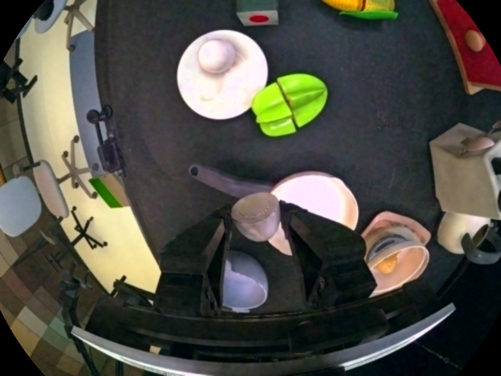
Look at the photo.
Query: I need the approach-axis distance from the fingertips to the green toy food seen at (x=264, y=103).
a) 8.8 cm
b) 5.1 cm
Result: b
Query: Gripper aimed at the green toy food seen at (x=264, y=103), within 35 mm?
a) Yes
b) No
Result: b
